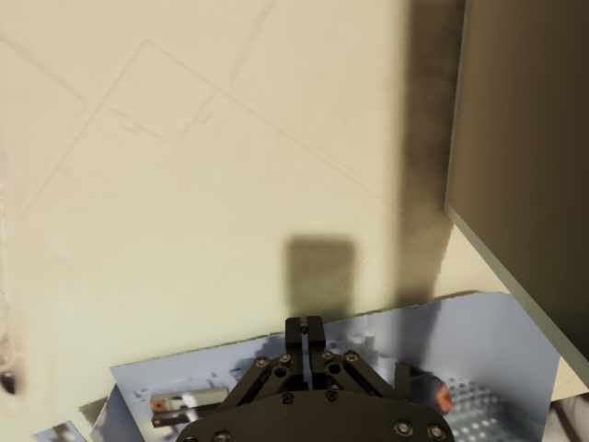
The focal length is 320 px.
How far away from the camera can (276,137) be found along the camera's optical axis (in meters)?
0.167

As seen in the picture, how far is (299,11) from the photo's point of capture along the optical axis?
0.150 m

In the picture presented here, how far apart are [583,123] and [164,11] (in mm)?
157

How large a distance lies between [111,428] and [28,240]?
116 mm

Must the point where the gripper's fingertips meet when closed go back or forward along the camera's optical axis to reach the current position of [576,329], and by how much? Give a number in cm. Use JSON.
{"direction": "back", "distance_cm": 8.7}

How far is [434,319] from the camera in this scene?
21.0 centimetres

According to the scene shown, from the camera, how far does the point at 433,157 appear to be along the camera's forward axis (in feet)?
0.619

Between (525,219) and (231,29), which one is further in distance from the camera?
(231,29)

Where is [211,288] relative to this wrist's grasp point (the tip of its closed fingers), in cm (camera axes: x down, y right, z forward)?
(-1.7, -5.5, 2.1)

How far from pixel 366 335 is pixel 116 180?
0.173 meters

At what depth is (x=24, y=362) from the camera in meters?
0.184

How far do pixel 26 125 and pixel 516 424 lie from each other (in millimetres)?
352

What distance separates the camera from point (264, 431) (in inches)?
4.20

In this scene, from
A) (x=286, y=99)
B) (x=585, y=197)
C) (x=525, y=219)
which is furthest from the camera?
(x=286, y=99)

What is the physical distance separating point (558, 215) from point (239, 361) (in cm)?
18.0

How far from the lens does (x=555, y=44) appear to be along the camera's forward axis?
0.298ft

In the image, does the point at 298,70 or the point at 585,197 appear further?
the point at 298,70

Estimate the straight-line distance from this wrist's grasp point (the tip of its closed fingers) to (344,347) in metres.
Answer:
0.055

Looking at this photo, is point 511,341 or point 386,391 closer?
point 386,391

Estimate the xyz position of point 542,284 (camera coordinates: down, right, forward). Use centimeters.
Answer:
(1.9, 7.6, 9.8)

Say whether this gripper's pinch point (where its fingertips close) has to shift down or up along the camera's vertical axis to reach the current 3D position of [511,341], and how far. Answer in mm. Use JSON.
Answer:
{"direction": "down", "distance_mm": 22}

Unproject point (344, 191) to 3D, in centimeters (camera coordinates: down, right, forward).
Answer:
(-1.7, 2.9, 18.5)

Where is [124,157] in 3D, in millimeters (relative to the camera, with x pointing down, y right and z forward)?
(-31, -83, 157)

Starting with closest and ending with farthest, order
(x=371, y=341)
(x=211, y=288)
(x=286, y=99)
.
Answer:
(x=286, y=99), (x=211, y=288), (x=371, y=341)

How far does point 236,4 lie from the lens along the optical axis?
144 millimetres

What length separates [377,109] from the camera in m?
0.172

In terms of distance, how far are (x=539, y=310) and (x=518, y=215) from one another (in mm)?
32
